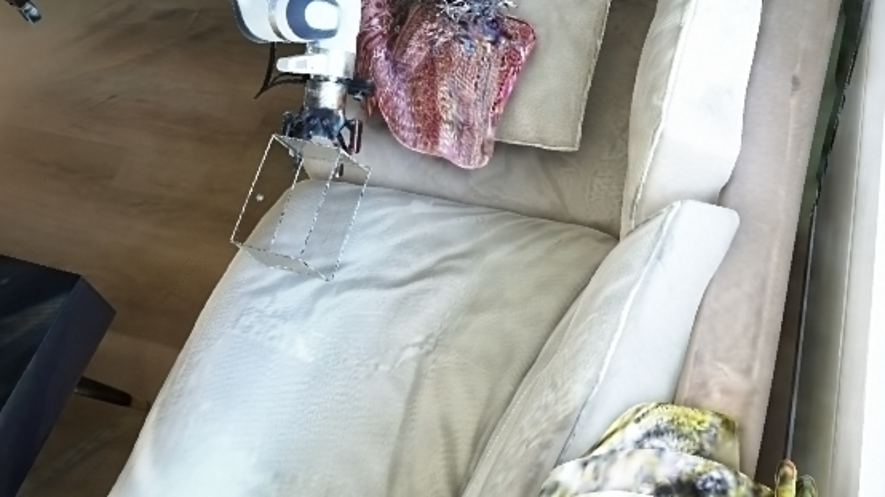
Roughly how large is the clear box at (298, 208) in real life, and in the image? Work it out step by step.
Real size ≈ 23.0 cm
Edges: (278, 268), (321, 144)
Size in the image = √((321 - 278)² + (268 - 144)²) = 131 px
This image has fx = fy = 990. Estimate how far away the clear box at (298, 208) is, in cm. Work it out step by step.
Depth = focal length × real size / size in the image = 990 × 23.0 / 131 = 173.8 cm
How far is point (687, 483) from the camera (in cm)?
109.9
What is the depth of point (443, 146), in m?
1.722
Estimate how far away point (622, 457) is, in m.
1.151
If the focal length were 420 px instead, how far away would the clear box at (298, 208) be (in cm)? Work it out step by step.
Depth = focal length × real size / size in the image = 420 × 23.0 / 131 = 73.7 cm
